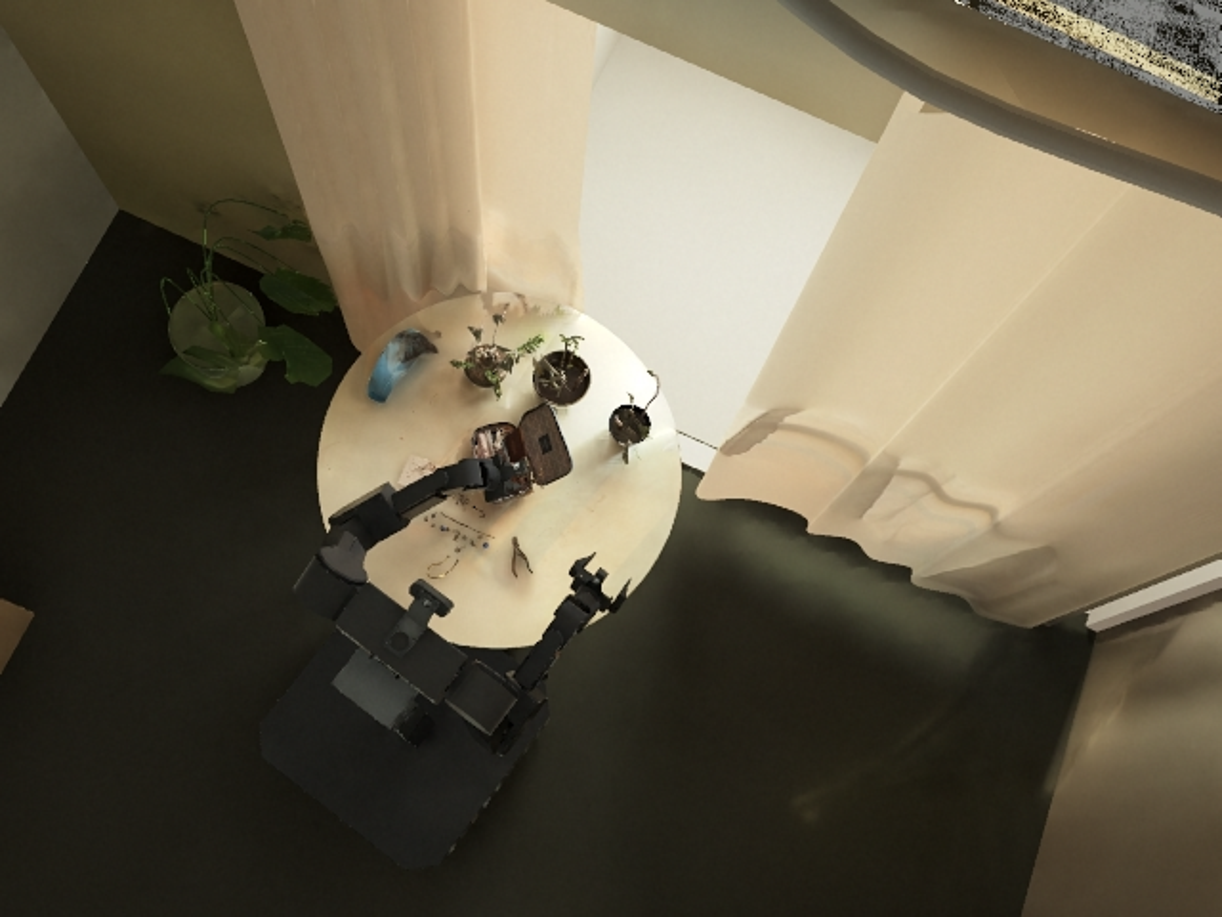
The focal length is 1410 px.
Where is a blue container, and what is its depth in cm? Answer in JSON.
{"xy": [398, 358], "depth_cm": 352.6}
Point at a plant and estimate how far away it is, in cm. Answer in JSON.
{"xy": [484, 367], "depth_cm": 349.6}
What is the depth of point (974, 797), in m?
4.061
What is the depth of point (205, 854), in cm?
389.2
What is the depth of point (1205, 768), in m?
3.196
